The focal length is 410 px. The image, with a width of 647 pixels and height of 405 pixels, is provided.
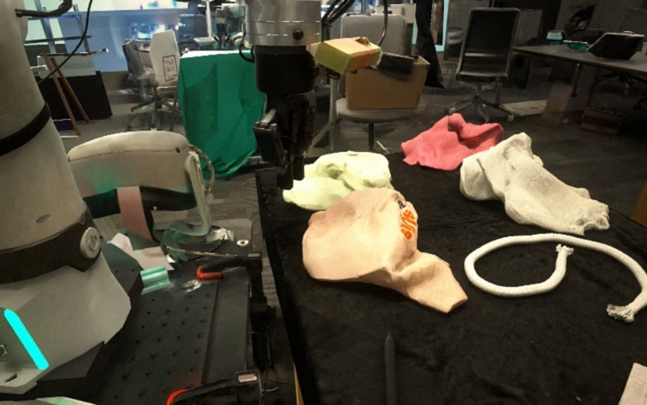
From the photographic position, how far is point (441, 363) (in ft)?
1.46

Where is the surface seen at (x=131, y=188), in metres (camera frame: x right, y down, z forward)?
(-0.267, -0.019, 0.563)

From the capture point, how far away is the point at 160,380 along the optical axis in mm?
460

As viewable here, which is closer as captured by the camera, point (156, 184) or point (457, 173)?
point (156, 184)

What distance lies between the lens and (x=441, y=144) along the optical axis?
3.000ft

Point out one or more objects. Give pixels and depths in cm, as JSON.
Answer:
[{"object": "white cloth", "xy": [525, 177], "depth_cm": 70.1}, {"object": "white rope", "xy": [515, 291], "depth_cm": 52.4}, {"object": "peach cloth", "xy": [386, 258], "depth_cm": 51.0}]

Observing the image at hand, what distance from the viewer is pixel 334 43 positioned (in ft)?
1.41

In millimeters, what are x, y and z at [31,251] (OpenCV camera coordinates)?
(-271, 46, 376)

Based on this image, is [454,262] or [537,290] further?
[454,262]

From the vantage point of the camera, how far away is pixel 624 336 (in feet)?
1.54

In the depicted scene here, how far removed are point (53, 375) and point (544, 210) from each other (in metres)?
0.71

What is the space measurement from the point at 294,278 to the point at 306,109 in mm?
234

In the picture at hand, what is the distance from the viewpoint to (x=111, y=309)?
1.508ft

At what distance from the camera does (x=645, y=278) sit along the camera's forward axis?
540mm

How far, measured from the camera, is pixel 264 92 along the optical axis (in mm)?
489

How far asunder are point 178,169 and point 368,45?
30.8cm

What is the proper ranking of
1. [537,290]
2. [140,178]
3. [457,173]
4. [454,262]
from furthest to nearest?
[457,173], [454,262], [140,178], [537,290]

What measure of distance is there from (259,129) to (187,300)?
27.4cm
